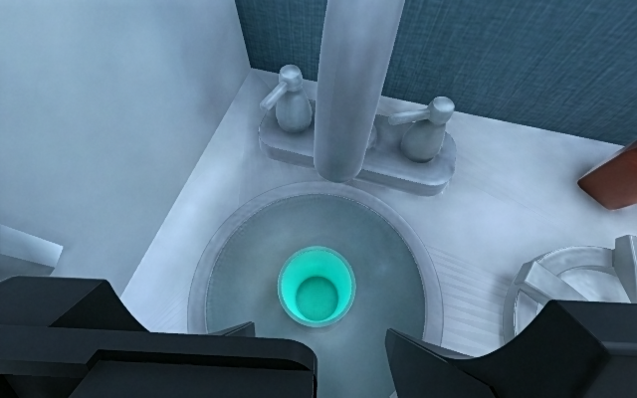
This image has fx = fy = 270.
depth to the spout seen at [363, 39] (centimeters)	6
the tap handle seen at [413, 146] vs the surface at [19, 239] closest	surface at [19, 239]
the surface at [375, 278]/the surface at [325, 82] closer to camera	surface at [325, 82]
